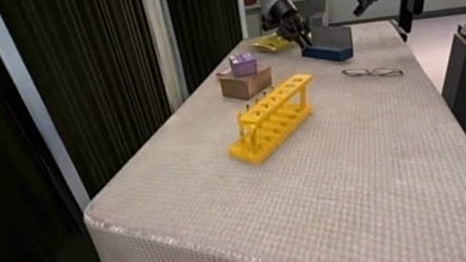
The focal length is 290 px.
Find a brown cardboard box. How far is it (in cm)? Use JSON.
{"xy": [263, 80], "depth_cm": 77.0}
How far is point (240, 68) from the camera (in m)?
0.732
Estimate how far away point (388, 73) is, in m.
0.703
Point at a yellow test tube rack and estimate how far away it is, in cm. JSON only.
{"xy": [281, 119], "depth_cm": 59.5}
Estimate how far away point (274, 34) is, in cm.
113.7
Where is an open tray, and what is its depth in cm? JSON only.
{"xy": [340, 47], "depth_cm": 87.1}
